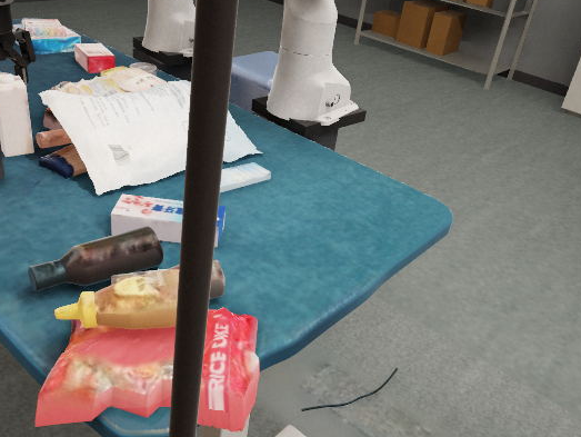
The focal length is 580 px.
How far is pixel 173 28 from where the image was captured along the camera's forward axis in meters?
1.49

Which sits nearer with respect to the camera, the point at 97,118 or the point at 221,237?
the point at 221,237

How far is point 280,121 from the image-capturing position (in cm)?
125.3

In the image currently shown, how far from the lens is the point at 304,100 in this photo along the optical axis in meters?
1.22

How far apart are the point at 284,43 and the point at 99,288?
2.222ft

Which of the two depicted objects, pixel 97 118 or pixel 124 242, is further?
pixel 97 118

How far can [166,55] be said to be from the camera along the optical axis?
1.49 metres

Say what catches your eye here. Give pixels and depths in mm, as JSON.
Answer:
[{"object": "honey bottle", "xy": [142, 298], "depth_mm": 626}, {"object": "white plastic bag", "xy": [133, 125], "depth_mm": 984}, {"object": "dark bottle", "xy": [80, 261], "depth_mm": 702}]

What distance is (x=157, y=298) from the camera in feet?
2.06

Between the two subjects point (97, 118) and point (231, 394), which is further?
point (97, 118)

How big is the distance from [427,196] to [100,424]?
0.70 metres

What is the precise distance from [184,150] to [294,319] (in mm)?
418

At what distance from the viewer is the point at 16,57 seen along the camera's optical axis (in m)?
1.05

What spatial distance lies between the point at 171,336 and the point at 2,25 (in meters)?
0.67

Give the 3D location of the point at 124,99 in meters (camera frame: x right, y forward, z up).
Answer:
(-0.285, 0.997, 0.205)

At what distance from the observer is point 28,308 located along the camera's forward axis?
0.69 m

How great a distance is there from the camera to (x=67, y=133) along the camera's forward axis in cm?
98.7

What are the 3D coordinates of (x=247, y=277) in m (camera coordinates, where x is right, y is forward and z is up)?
(-0.059, 0.787, -0.080)
